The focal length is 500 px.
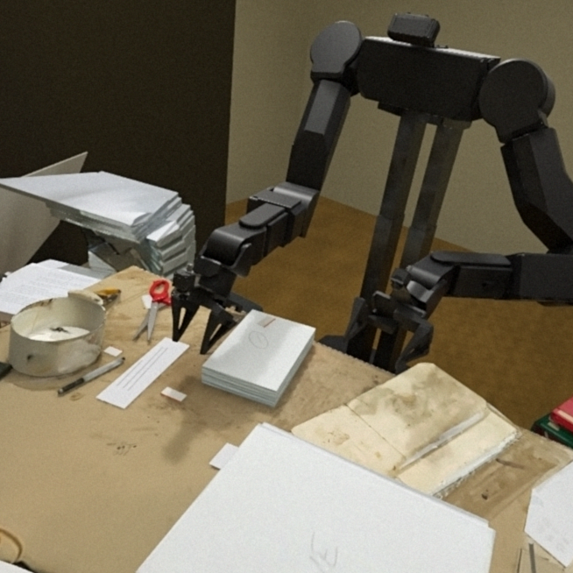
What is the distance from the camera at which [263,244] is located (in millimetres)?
902

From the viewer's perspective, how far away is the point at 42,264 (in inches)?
57.60

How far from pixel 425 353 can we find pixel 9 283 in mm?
1073

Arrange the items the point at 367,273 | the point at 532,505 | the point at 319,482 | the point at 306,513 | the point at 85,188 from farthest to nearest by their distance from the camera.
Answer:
1. the point at 85,188
2. the point at 367,273
3. the point at 532,505
4. the point at 319,482
5. the point at 306,513

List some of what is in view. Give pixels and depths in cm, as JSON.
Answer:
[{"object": "white rectangular block", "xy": [270, 561], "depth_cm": 43.3}]

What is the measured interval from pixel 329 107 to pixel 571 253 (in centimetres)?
57.7

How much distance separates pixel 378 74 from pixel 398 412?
0.702 meters

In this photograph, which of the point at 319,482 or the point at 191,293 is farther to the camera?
the point at 191,293

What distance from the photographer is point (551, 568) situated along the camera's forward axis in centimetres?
63.0

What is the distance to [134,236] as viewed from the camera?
4.423 ft

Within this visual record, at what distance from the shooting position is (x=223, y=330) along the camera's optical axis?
0.850 m

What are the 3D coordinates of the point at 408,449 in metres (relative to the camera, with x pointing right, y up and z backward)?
(0.197, -0.263, -0.792)

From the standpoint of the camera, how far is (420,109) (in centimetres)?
106.0

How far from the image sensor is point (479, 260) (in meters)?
0.932

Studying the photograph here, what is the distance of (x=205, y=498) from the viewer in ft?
1.587

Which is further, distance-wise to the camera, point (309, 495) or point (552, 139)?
point (552, 139)

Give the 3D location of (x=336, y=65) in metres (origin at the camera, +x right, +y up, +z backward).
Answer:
(0.108, 0.474, -1.124)

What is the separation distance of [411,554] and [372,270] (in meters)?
1.004
